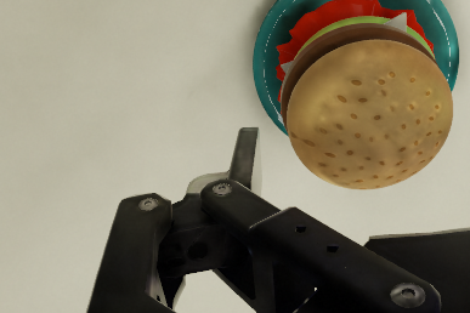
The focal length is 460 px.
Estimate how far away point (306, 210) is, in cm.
26.3
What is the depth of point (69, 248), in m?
0.27
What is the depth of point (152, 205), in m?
0.11
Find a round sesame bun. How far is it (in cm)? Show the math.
Pixel: (337, 135)
Opposite edges: (312, 172), (427, 57)
Size in the image = √((427 − 312)² + (172 − 57)²) = 163 px
Real size ≈ 6.1 cm
Depth = focal length × real size ÷ size in the image = 460 × 6.1 ÷ 163 = 17.2 cm
